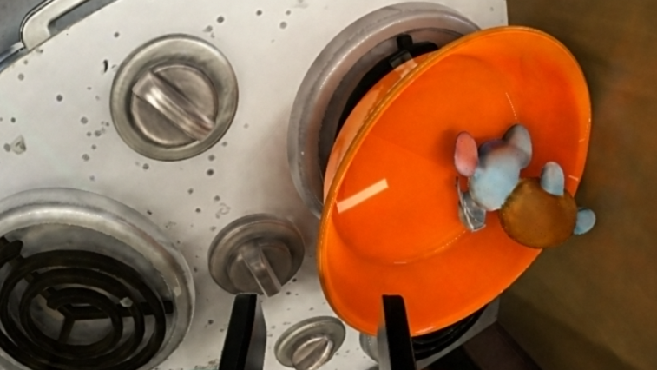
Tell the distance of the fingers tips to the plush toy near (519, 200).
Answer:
11.5 centimetres
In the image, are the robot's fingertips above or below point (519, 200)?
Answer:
below
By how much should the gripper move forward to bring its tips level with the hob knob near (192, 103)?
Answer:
5.7 centimetres
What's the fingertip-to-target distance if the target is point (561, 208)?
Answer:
12.8 centimetres
